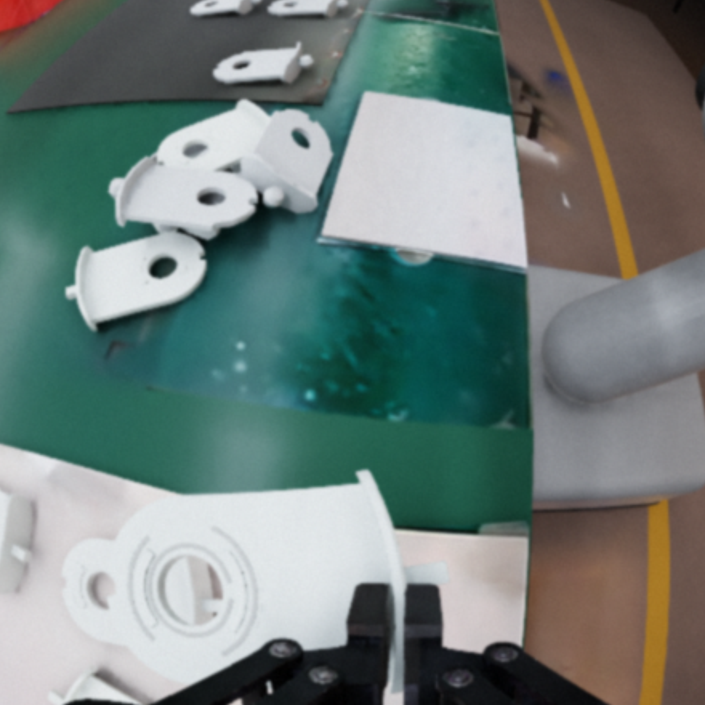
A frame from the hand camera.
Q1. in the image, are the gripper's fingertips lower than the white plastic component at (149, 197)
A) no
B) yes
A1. B

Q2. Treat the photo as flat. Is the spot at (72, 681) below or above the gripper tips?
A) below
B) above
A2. A

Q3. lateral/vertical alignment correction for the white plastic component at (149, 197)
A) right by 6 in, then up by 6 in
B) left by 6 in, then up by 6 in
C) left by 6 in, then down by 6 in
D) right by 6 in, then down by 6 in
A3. B

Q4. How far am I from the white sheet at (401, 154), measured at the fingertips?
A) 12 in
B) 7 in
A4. A

